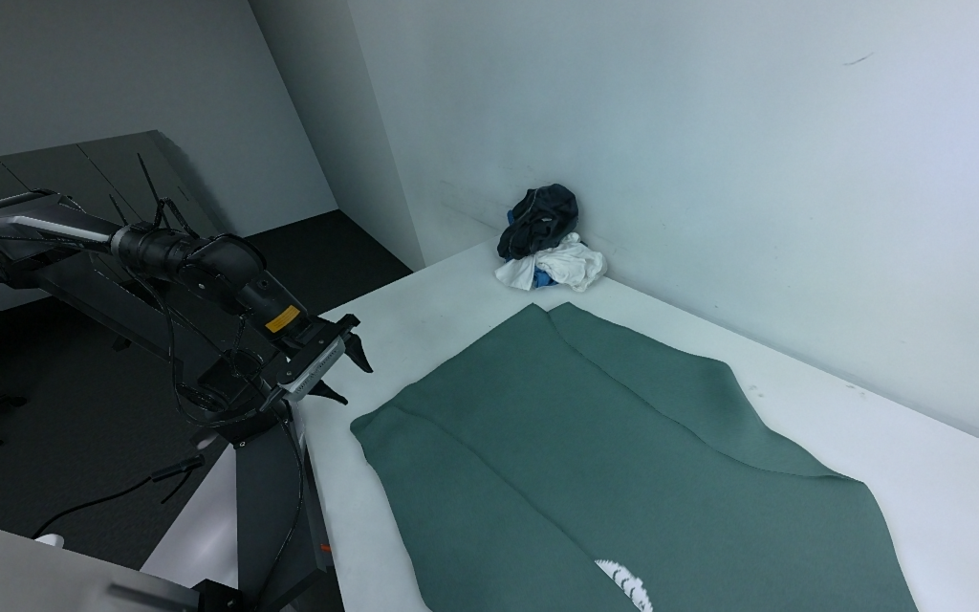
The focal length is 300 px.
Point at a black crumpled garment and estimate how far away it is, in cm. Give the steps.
Location: (545, 209)
Opposite edges: (513, 258), (566, 189)
Size in the image = √((566 - 513)² + (258 - 189)²) = 87 px
Real size ≈ 23.3 cm
Depth = focal length · real size / size in the image = 300 · 23.3 / 87 = 80.3 cm
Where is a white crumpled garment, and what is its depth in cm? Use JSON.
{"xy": [585, 263], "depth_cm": 79.6}
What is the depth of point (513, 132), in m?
0.902
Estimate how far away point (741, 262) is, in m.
0.578
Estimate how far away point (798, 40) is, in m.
0.407
